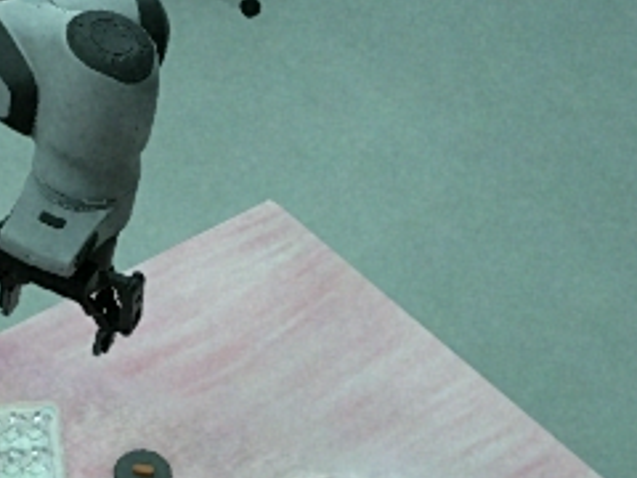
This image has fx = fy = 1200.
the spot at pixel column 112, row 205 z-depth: 97.5 cm
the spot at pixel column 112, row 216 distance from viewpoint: 97.8 cm
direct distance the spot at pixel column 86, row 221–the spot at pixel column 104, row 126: 9.3 cm
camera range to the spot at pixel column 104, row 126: 90.9 cm
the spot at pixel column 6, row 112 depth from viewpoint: 94.4 cm
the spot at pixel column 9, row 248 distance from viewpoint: 95.0 cm
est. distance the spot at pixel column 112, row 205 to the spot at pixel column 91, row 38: 14.6 cm
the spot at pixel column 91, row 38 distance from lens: 89.7 cm
